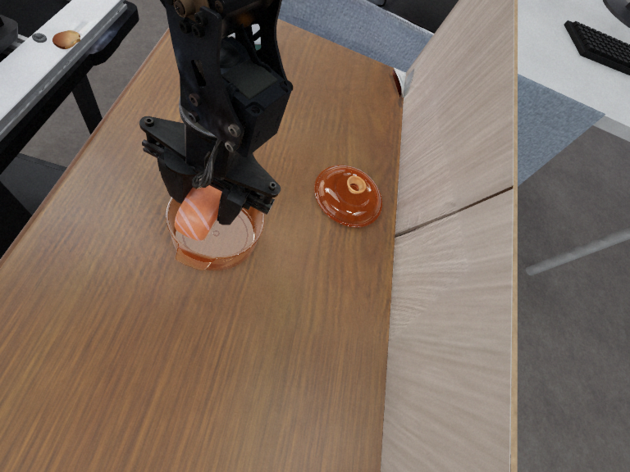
Which object lies further away from the lens, the spot at [11, 331] or the keyboard at [586, 38]? The keyboard at [586, 38].
In three-dimensional space, how far apart are the orange transparent lid at [334, 191] and the keyboard at [586, 38]? Roughly 88.0 cm.
I'm wondering how far the spot at [373, 179] is from the spot at [112, 415]. Roughly 35.3 cm.
Work out how far the spot at [101, 449] is from the spot at [267, 372]. Roughly 12.6 cm.
Tell me which of the orange transparent lid at [334, 191] and the spot at [182, 65] sits nearer to the lens. The spot at [182, 65].
What's the length of the vector from the spot at [182, 65] to the spot at [11, 331]? Roughly 24.4 cm.
Which is farther out, the spot at [373, 179] or the spot at [267, 372]? The spot at [373, 179].
